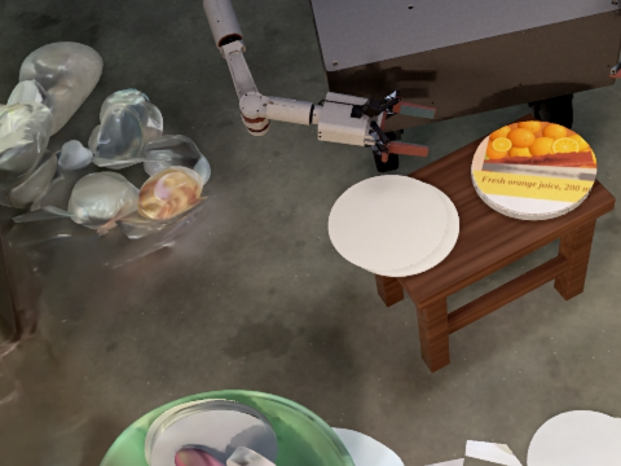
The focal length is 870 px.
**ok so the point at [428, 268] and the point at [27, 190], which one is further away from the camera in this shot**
the point at [27, 190]

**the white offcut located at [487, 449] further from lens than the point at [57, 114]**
no

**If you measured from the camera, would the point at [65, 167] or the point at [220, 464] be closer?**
the point at [220, 464]

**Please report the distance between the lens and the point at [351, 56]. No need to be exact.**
1.6 m

